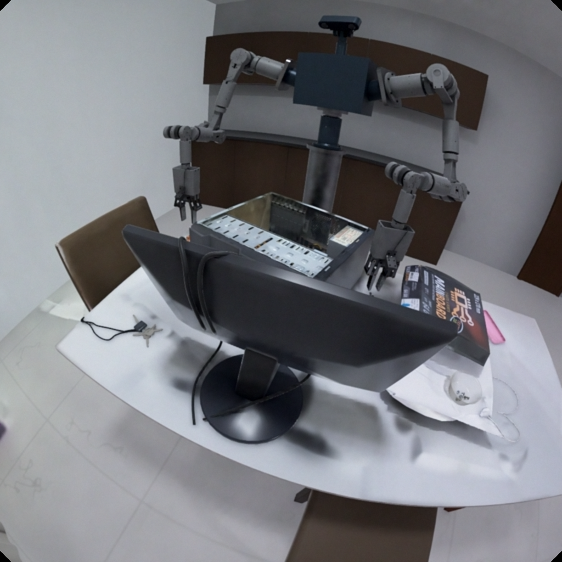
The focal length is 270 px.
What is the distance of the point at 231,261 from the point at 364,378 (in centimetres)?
25.7

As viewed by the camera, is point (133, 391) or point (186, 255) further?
point (133, 391)

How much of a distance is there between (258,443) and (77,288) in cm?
76.1

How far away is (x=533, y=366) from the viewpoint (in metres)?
0.611

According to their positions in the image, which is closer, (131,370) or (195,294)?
(195,294)

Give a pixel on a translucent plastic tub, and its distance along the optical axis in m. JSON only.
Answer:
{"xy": [465, 378], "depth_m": 0.519}

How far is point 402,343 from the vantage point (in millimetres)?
274

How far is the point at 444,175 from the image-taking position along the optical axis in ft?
2.356

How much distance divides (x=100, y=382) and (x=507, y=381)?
111.3 centimetres

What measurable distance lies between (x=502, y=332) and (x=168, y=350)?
1.094 metres

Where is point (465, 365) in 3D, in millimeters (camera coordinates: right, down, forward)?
(486, 223, 566)

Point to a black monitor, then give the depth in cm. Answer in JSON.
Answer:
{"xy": [293, 312], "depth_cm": 30.6}

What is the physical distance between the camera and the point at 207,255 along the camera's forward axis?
1.003 feet

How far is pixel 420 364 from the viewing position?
1.038ft

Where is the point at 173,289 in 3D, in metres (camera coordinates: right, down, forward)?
(-0.157, 0.012, 0.370)

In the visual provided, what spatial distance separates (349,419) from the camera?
50.5cm

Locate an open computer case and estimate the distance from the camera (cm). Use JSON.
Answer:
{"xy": [349, 257], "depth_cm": 66.3}

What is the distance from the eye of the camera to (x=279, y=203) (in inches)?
38.67

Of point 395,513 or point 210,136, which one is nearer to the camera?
point 395,513

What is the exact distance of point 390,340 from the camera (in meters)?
0.278
